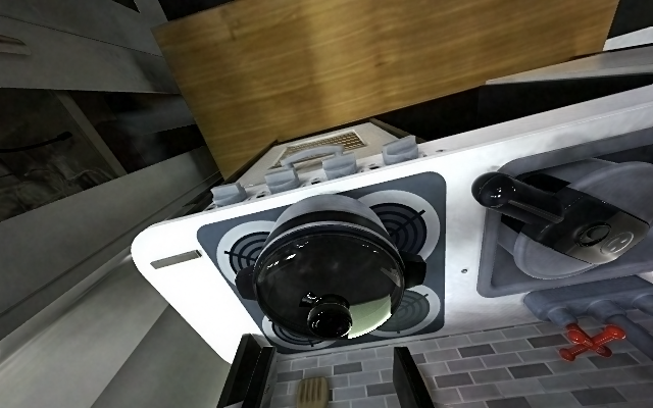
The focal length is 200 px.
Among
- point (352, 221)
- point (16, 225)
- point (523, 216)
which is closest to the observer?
point (352, 221)

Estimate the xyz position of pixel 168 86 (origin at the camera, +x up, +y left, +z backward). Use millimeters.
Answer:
(414, 553, -712)

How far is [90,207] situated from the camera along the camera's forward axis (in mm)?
424

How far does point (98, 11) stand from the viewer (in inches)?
20.85

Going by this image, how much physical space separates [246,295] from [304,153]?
196 mm

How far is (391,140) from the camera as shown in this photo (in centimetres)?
34.9

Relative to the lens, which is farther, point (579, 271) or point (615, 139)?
point (579, 271)

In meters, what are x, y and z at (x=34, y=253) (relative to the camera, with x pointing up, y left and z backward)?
(-0.083, 0.487, -0.338)

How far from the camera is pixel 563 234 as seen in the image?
17.0 cm

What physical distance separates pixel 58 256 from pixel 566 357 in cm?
75.9

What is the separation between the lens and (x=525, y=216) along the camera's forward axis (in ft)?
0.538

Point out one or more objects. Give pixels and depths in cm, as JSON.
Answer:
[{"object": "grey pot", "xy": [284, 225], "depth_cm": 15.2}, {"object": "black lid", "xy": [332, 276], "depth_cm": 13.6}, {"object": "red cross faucet handle", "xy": [599, 340], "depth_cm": 20.8}]

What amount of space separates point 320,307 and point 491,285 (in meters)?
0.242

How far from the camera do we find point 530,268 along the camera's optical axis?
0.208m

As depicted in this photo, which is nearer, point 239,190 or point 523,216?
point 523,216

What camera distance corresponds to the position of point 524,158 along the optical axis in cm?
17.5

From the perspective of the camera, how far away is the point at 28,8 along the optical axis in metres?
0.397

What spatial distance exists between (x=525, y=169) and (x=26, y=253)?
2.268ft
